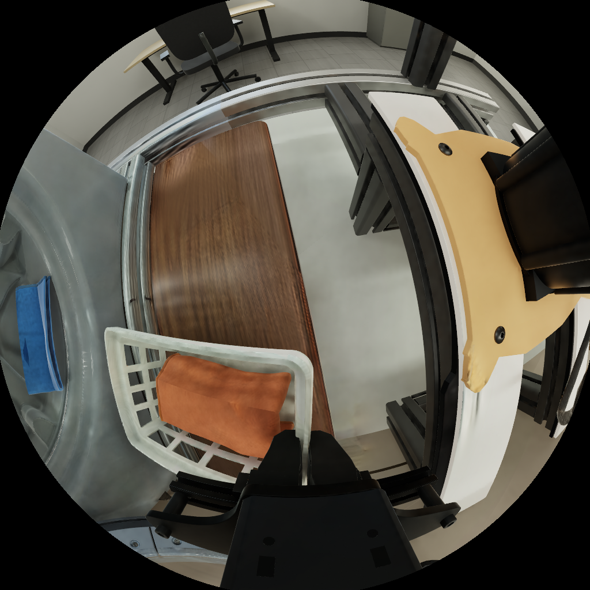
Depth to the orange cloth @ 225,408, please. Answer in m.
The depth is 0.106 metres.
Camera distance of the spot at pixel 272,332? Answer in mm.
I'd say 182 millimetres.
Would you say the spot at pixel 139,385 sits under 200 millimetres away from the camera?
yep
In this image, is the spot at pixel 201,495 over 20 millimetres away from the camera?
yep
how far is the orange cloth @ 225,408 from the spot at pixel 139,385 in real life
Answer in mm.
My estimate is 82 millimetres.
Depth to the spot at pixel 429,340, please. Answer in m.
The camera is 0.111 metres from the spot at pixel 429,340.
